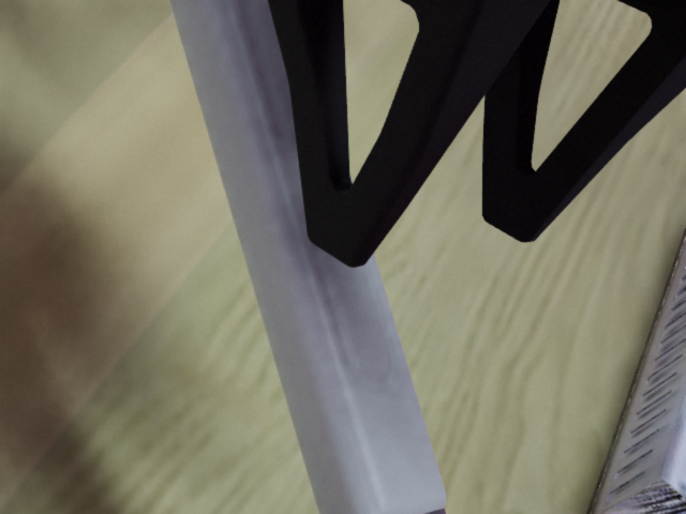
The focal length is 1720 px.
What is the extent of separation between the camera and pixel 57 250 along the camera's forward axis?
49.7cm

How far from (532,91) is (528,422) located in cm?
21.6

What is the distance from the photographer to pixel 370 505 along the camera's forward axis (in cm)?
37.4

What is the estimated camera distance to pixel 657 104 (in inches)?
14.75

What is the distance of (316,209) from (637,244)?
1.205 ft

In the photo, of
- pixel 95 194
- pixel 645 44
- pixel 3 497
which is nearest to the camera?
pixel 645 44

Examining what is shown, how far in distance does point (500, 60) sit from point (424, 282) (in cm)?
28.5

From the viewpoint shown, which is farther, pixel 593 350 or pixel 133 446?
pixel 593 350

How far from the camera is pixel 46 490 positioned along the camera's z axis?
1.471 ft

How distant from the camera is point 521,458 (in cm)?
57.6

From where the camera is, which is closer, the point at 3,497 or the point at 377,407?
the point at 377,407

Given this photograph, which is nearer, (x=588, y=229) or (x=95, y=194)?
(x=95, y=194)

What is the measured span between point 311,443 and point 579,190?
0.271 ft

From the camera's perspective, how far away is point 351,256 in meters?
0.345

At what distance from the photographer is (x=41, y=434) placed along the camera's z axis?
45.7 cm

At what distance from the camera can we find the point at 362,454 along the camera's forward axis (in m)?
0.376

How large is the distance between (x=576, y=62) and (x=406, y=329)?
0.217 m

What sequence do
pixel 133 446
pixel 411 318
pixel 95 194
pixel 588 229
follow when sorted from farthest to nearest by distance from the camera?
1. pixel 588 229
2. pixel 411 318
3. pixel 95 194
4. pixel 133 446

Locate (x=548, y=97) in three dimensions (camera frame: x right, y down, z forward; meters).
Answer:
(0.085, -0.066, 0.715)

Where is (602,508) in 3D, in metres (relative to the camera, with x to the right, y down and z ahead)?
(0.087, 0.084, 0.573)

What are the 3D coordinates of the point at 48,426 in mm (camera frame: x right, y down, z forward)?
(-79, 45, 460)

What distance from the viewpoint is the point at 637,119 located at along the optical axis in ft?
1.229

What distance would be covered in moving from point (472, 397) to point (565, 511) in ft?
0.161
